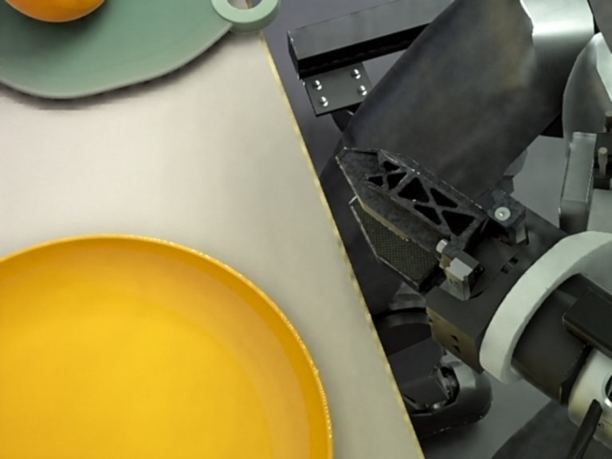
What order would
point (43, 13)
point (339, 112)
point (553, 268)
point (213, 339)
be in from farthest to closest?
point (339, 112) > point (43, 13) > point (213, 339) > point (553, 268)

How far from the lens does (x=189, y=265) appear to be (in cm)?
56.6

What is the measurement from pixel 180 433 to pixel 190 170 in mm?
126

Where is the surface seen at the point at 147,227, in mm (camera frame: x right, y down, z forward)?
(-71, -1, 595)

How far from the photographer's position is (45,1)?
600 millimetres

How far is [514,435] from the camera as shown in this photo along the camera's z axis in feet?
2.389

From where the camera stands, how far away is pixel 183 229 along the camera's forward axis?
594 mm

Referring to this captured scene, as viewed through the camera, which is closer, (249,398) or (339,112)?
(249,398)

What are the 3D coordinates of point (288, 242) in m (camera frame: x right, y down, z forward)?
(-0.008, 0.006, 0.589)

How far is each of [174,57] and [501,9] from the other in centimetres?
21.1

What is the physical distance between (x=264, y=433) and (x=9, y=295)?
0.125 meters

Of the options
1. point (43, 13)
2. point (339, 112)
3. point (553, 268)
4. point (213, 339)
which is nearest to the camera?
point (553, 268)

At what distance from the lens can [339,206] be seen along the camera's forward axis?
86.1 cm

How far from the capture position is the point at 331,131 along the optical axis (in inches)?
60.56

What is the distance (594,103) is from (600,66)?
0.062 ft

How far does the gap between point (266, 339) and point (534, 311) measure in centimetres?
11.2

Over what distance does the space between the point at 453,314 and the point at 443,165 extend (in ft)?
0.828

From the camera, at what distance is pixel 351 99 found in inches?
56.18

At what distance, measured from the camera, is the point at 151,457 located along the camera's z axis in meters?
0.542

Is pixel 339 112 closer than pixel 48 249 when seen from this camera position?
No

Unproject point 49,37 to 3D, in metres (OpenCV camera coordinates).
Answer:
(-0.122, -0.091, 0.631)

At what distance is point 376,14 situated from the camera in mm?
1426
